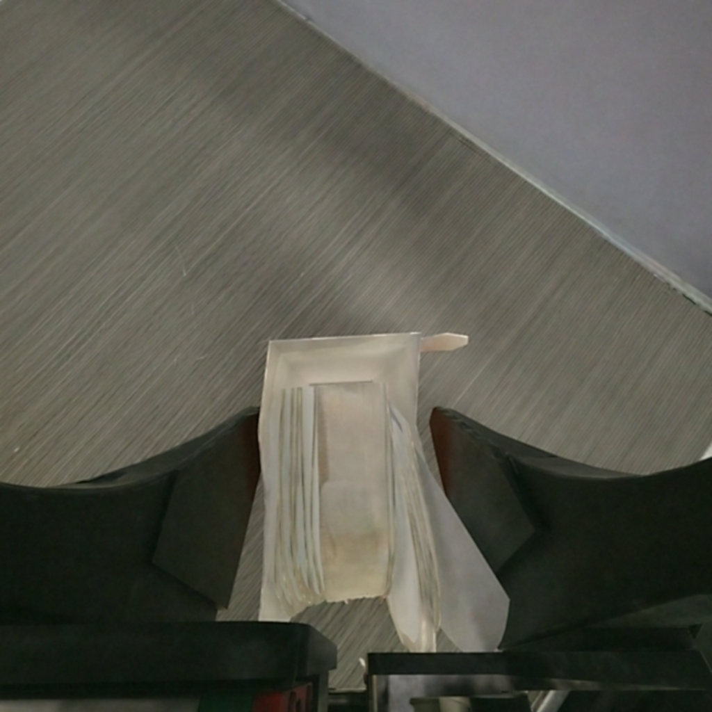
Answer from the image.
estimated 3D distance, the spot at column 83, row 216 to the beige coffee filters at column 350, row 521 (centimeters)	31.8
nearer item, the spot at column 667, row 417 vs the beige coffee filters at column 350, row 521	beige coffee filters at column 350, row 521
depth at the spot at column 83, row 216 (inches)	10.6
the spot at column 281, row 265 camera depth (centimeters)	26.1
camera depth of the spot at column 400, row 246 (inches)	10.4
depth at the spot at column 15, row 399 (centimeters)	24.3
